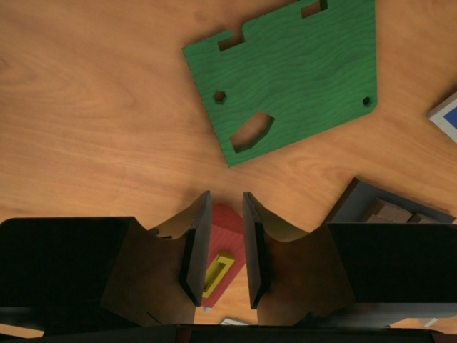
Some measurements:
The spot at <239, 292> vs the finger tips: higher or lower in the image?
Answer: Lower.
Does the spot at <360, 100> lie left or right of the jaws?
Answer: Right.
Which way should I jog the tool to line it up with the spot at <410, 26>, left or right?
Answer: Right.
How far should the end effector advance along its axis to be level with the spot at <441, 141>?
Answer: Around 3.6 inches.
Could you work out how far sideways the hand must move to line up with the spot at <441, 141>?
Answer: Right by 8.9 inches.
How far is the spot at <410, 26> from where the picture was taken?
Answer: Around 7.0 inches.
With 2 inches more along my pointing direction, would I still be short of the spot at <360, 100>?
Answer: Yes.
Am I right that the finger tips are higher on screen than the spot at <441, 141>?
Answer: No.
